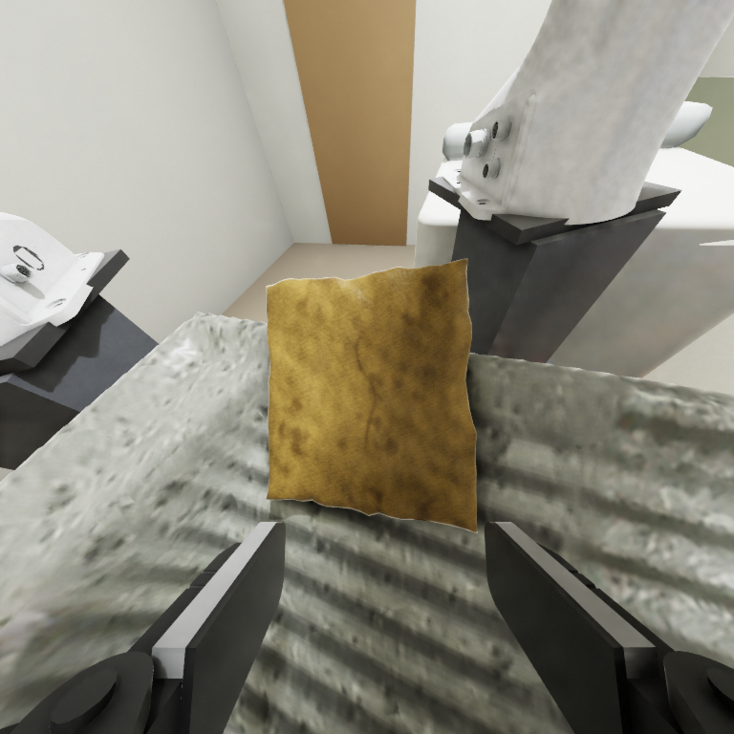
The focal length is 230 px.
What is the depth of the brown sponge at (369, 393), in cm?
12.2
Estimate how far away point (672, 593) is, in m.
0.10
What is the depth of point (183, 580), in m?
0.14
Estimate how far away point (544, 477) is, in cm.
11.1
